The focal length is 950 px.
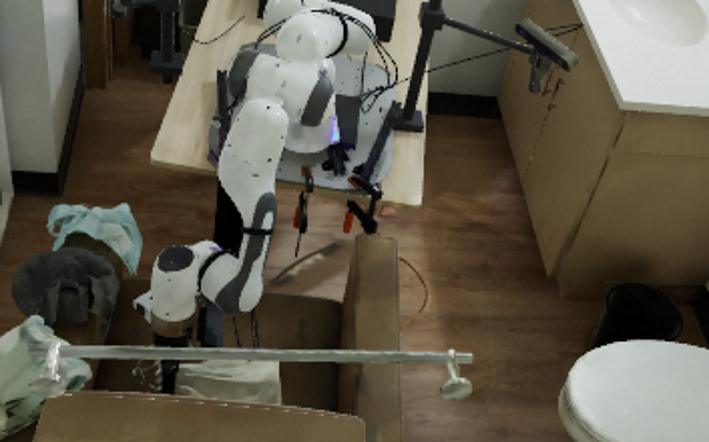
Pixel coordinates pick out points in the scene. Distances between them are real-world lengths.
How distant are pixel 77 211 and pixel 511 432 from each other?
55.93 inches

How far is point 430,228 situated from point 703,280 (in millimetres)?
951

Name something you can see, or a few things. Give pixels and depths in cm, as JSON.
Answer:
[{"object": "dark gray cloth", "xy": [63, 298], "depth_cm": 194.9}, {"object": "light blue cloth", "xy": [113, 222], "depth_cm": 217.6}]

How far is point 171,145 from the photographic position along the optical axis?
2369 mm

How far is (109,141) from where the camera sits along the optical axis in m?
3.449

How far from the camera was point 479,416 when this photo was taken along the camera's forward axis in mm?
2842

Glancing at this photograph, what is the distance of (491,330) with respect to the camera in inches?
121.49

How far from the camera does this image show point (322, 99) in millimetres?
1865

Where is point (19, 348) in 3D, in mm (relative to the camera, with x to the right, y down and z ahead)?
(-632, 240, 1841)

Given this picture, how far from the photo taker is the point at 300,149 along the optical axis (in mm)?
2349

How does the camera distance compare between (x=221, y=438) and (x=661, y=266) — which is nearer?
(x=221, y=438)

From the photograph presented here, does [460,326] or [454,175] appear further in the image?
[454,175]

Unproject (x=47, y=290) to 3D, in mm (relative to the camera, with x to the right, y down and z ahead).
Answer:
(-616, 138, 1952)

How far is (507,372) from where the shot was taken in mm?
2974

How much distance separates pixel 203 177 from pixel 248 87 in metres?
1.572

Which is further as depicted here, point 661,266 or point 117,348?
point 661,266

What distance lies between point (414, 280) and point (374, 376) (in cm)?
119.7

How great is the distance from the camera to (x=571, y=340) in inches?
122.26
